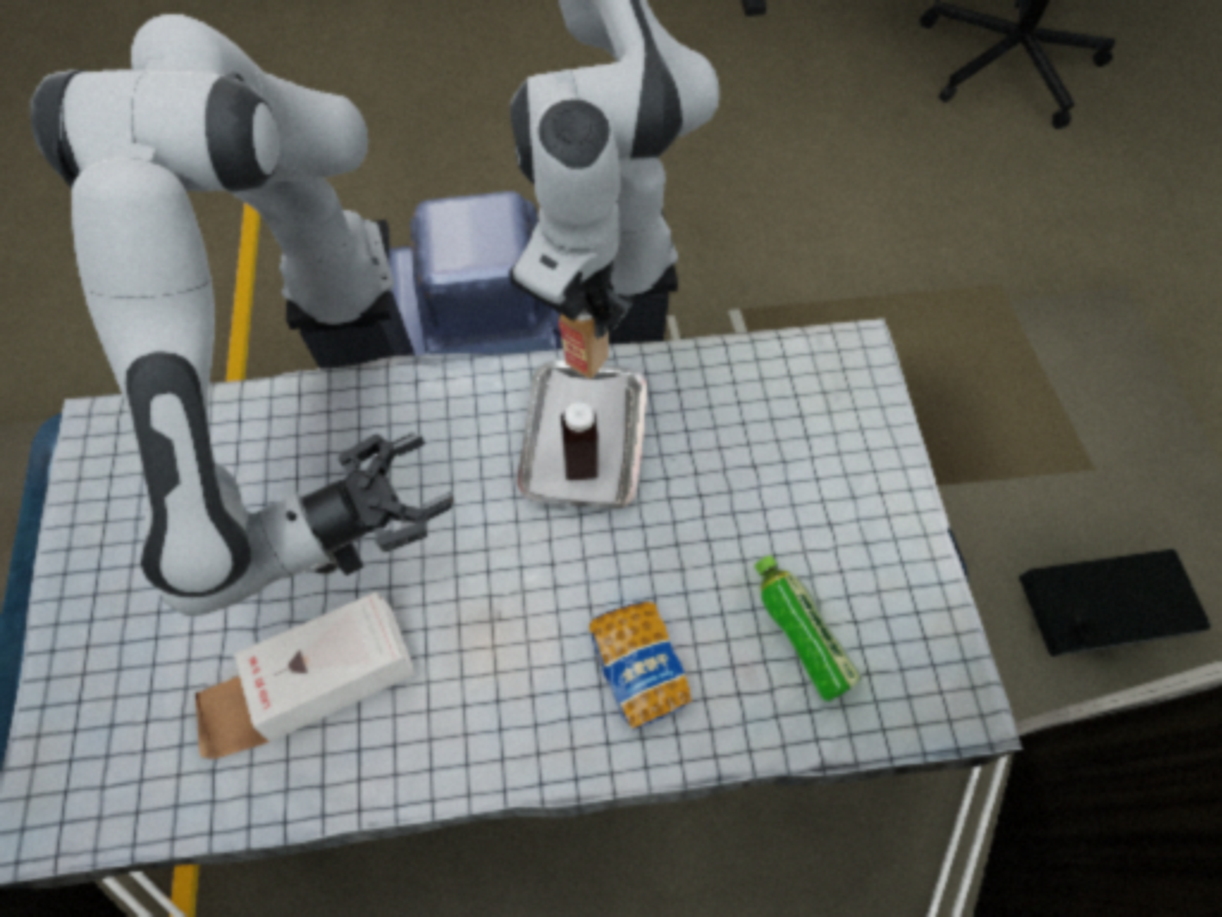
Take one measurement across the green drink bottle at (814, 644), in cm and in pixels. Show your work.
Physical size ≈ 19.5 cm
Edges: (767, 568), (844, 692)
Apparent size = √((844 − 767)² + (692 − 568)²) = 146 px
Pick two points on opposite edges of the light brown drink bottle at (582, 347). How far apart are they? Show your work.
Physical size ≈ 6.4 cm
Edges: (563, 347), (608, 347)
Apparent size = 608 − 563 = 45 px
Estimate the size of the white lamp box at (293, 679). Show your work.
Physical size ≈ 30.4 cm
Edges: (198, 721), (400, 633)
Apparent size = √((400 − 198)² + (721 − 633)²) = 220 px
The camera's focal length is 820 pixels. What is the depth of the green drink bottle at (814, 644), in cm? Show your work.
Depth = focal length × physical size ÷ apparent size = 820 × 19.5 ÷ 146 = 109.5 cm
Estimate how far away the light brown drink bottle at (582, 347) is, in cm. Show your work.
Depth = focal length × physical size ÷ apparent size = 820 × 6.4 ÷ 45 = 116.6 cm
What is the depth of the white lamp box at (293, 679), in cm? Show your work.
Depth = focal length × physical size ÷ apparent size = 820 × 30.4 ÷ 220 = 113.3 cm
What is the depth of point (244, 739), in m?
1.10
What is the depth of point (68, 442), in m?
1.29
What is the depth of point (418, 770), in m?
1.09
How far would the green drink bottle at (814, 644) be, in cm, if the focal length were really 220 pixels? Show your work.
Depth = focal length × physical size ÷ apparent size = 220 × 19.5 ÷ 146 = 29.4 cm
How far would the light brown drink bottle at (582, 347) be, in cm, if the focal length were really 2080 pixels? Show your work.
Depth = focal length × physical size ÷ apparent size = 2080 × 6.4 ÷ 45 = 295.8 cm
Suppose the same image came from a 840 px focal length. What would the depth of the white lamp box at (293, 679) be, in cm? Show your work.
Depth = focal length × physical size ÷ apparent size = 840 × 30.4 ÷ 220 = 116.1 cm
